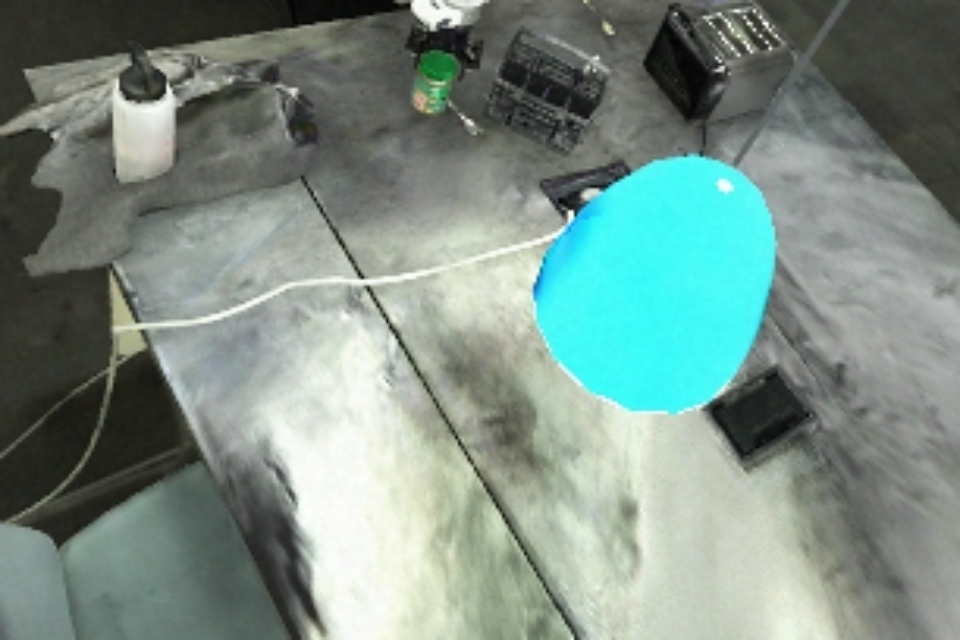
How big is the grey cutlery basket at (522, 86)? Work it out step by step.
True size ≈ 23.2 cm
Edges: (499, 66), (595, 115)
Size in the image = √((595 - 499)² + (115 - 66)²) = 108 px
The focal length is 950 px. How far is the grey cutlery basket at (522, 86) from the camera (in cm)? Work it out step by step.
Distance = focal length · true size / size in the image = 950 · 23.2 / 108 = 204.1 cm
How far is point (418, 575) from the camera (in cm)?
142.5
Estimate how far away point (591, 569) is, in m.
1.52
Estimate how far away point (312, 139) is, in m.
1.84
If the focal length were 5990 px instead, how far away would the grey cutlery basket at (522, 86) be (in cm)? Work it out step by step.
Distance = focal length · true size / size in the image = 5990 · 23.2 / 108 = 1286.7 cm
